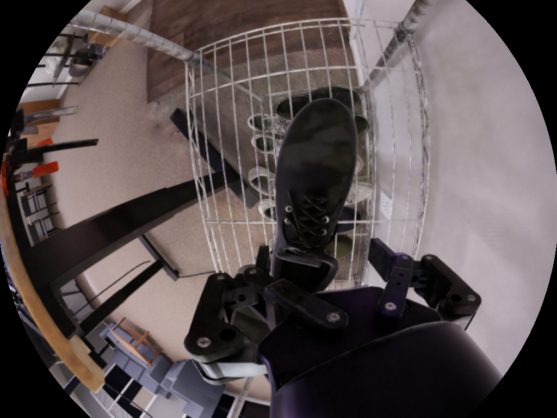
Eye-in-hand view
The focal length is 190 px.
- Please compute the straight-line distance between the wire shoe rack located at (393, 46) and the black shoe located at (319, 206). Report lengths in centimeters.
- about 34.3cm
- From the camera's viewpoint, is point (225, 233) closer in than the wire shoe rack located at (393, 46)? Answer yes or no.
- no
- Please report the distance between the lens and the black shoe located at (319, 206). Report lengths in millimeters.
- about 197mm
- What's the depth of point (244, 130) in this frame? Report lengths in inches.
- about 33.6in
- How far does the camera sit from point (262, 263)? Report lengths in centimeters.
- about 12.3cm
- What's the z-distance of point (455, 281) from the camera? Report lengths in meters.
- about 0.070m
